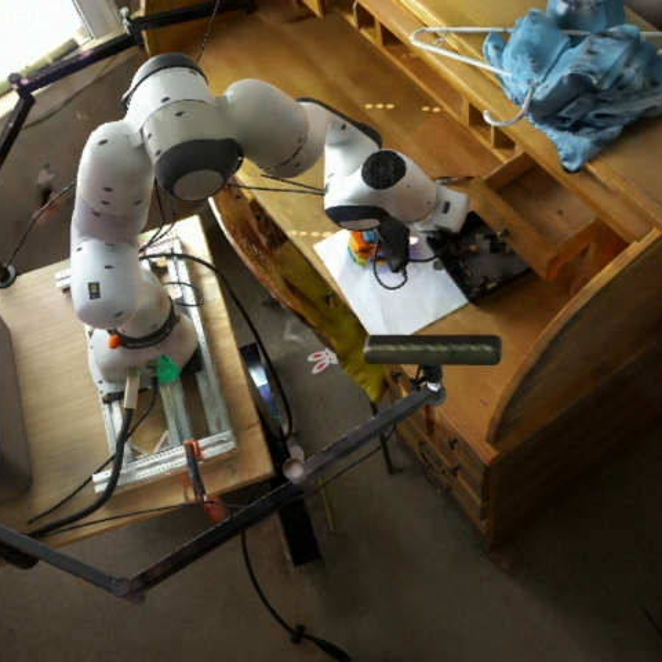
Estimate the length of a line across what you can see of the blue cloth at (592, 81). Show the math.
Physical size ≈ 24.3 cm
Edges: (532, 8), (628, 124)
Apparent size = √((628 - 532)² + (124 - 8)²) = 151 px
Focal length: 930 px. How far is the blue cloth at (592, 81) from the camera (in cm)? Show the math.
Depth = focal length · physical size / apparent size = 930 · 24.3 / 151 = 149.7 cm
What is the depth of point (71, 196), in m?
2.520
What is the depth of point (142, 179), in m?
1.315
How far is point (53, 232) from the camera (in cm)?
258.0
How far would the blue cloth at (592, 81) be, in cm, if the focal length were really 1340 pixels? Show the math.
Depth = focal length · physical size / apparent size = 1340 · 24.3 / 151 = 215.6 cm
